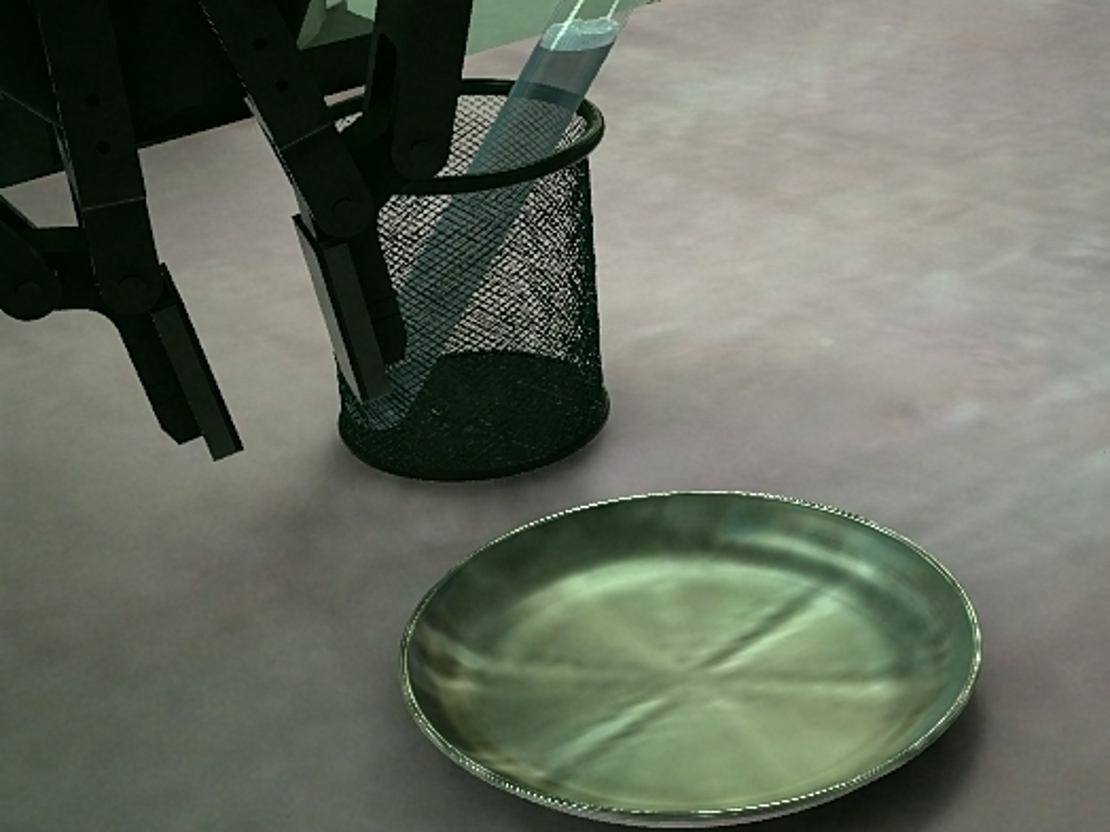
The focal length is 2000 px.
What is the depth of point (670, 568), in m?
0.53
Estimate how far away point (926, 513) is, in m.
0.56
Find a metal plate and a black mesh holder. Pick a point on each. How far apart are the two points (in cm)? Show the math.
Metal plate: pixel (632, 612), depth ≈ 51.7 cm
Black mesh holder: pixel (443, 437), depth ≈ 57.8 cm
Offset in the image plane ≈ 7.2 cm
Depth offset = 57.8 - 51.7 = 6.1 cm
Straight-line distance = sqrt(offset in the image plane^2 + depth offset^2) = sqrt(7.2^2 + 6.1^2) = 9.4 cm
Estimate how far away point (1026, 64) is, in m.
0.92
